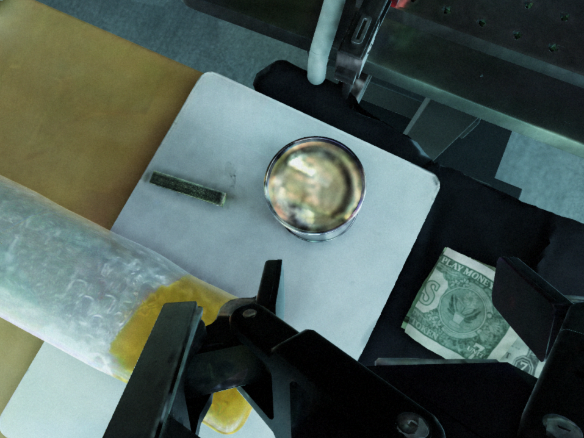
The distance from the camera to the small tin @ (315, 192) comes out to 22.0 cm.
As for pixel (16, 367) and pixel (252, 75), the farther away is pixel (252, 75).
The dark bar @ (206, 191) sits 27.4 cm from the camera.
The straight-line distance between the small tin @ (315, 192) and the dark bar @ (206, 191) is 9.3 cm.
Along the optical axis, pixel (118, 108) lies beyond pixel (448, 77) by 4.6 cm.
The z-distance from the camera to pixel (447, 35) is 26.9 cm.
